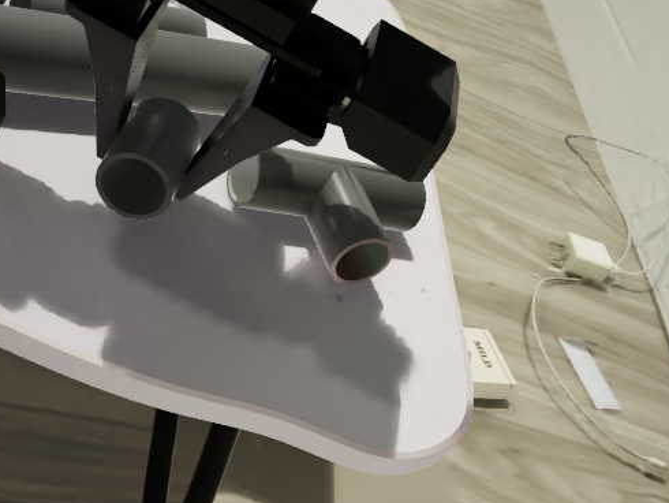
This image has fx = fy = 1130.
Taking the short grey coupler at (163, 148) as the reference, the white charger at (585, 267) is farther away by 735 millimeters.
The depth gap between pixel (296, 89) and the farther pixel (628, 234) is 860 millimeters.
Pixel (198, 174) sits 443 millimeters from the camera.
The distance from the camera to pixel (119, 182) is 453 millimeters.
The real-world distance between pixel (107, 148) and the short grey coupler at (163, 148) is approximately 25 millimeters.
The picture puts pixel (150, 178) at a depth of 466 millimeters.
